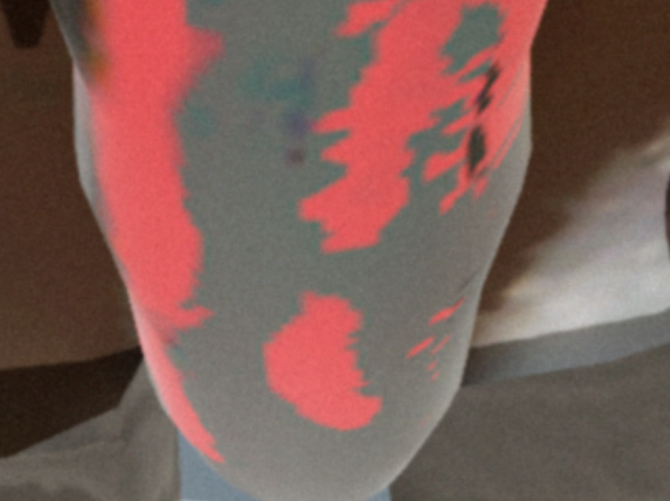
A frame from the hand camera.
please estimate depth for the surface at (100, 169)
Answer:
11.9 centimeters
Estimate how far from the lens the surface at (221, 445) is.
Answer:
14.5 centimeters
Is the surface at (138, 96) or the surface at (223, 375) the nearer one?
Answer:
The surface at (138, 96)
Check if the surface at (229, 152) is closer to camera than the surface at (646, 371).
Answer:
Yep
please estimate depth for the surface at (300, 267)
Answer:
11.5 centimeters
